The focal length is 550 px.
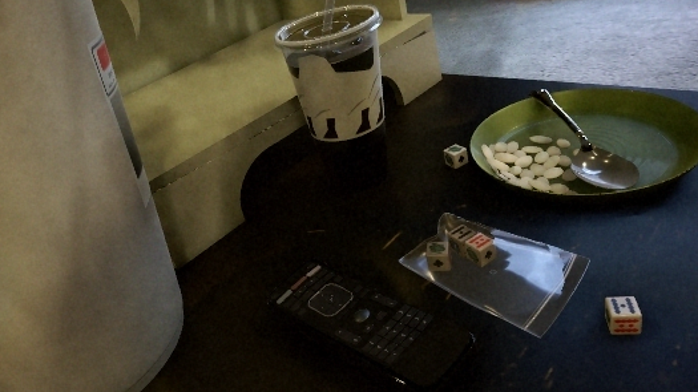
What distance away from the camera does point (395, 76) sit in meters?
0.64

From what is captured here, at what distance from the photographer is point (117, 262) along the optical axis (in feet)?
1.09

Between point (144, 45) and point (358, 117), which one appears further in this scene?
point (144, 45)

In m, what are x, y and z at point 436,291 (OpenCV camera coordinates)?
(0.062, 0.067, 0.390)

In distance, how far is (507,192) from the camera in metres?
0.47

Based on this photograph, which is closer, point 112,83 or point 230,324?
point 112,83

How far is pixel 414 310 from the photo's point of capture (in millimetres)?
350

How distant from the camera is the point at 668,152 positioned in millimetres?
465

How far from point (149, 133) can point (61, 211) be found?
0.25m

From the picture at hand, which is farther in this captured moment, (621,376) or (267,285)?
(267,285)

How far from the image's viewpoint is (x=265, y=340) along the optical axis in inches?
15.16

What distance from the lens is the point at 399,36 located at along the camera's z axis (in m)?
0.63

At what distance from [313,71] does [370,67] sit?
0.162 ft

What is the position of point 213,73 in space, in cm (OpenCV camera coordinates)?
(-16.7, -15.1, 66.1)

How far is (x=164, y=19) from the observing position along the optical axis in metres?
0.68

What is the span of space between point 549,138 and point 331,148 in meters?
0.20

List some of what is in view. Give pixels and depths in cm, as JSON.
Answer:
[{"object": "silver spoon", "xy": [606, 162], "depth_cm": 45.5}, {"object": "small clear packet", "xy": [524, 279], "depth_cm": 36.3}, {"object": "white die", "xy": [622, 311], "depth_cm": 32.2}, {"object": "disposable drink cup", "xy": [347, 128], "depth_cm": 48.1}]

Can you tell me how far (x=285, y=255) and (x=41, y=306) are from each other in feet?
0.66
